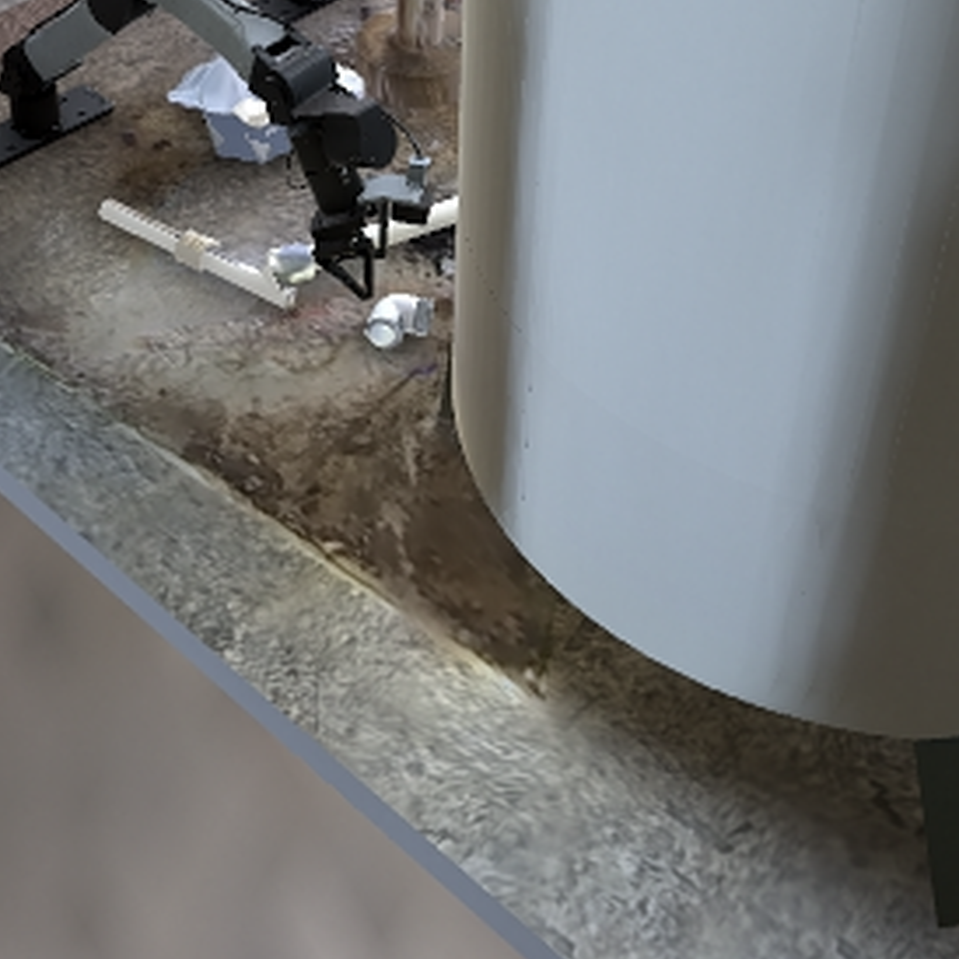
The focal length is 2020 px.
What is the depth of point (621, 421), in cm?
157.8
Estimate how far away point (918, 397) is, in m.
1.411
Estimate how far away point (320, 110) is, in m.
2.163
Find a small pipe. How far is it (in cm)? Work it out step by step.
Pixel: (285, 274)
Opposite edges: (217, 276), (314, 276)
Size in the image = 314 - 217 = 97 px
True size: about 11.5 cm
Distance from the camera = focal length * true size / size in the image = 2020 * 11.5 / 97 = 239.5 cm
